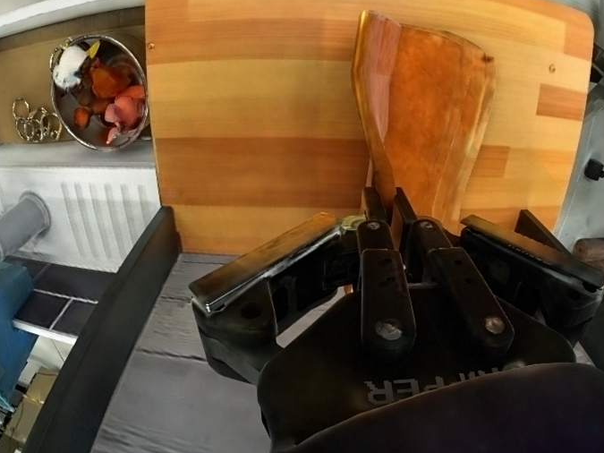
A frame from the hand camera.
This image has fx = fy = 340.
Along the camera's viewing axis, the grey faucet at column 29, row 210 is 25.8 cm out.
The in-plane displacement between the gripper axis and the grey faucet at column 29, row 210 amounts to 32.0 cm left and 5.1 cm down.
